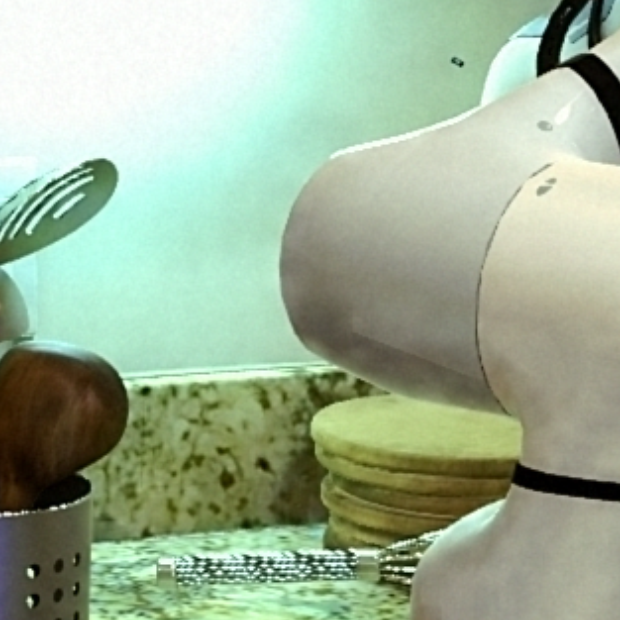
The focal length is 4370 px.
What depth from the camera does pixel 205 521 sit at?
2.78m

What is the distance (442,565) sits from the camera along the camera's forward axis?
70.06 inches

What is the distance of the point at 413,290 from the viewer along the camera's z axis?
176.3 cm

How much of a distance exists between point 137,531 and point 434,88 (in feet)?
1.13

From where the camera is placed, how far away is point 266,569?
2.59 meters

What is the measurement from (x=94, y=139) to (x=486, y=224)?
99.1 cm

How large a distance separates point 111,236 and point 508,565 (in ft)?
3.33

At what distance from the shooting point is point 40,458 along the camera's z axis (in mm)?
2173

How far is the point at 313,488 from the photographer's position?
2806 mm

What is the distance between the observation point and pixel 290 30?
2760 millimetres

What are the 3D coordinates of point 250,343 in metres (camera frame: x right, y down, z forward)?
(-0.038, 0.021, 2.793)

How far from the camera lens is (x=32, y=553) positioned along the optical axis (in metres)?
2.12

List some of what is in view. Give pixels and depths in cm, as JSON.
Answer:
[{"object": "metal whisk", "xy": [181, 569], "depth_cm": 257.3}, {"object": "round mat", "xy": [365, 510], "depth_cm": 266.9}, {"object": "wooden spoon", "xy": [48, 399], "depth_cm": 217.5}]

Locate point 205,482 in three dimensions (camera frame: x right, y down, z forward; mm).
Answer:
(-67, 109, 2771)
